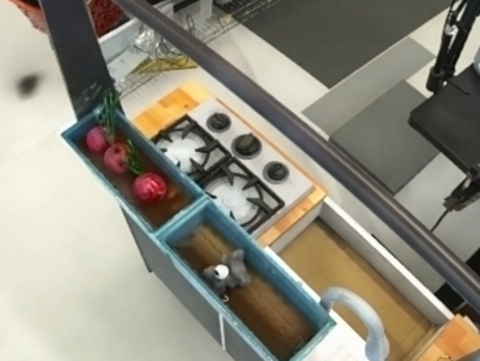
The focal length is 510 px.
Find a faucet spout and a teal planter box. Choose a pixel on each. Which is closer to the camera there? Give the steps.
Faucet spout: at (354, 303), depth: about 63.0 cm
Teal planter box: at (193, 240), depth: about 76.4 cm
Compare the depths: 63.0 < 76.4
Closer: faucet spout
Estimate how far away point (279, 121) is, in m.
0.395
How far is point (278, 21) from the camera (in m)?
1.919
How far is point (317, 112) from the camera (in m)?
1.731
